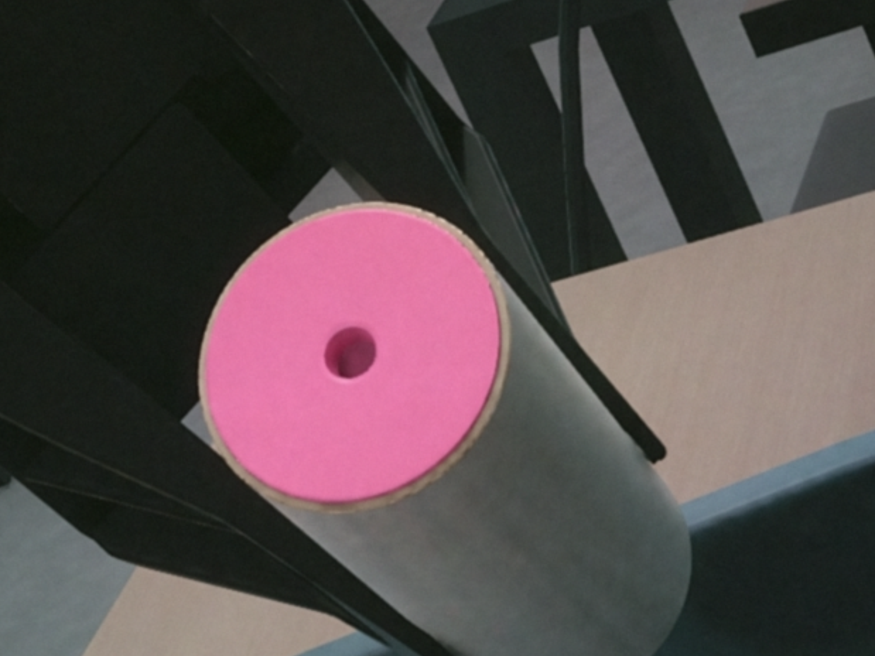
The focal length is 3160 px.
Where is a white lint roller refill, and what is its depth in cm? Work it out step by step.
Location: (546, 545)
Edges: (352, 571), (551, 339)
Apparent size = sqrt((551 - 352)^2 + (571 - 339)^2) = 306 px
Actual size: about 4.2 cm
Depth = focal length * actual size / apparent size = 3160 * 4.2 / 306 = 43.4 cm
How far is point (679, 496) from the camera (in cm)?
115.7
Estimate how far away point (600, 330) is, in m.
1.323
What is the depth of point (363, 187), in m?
0.483
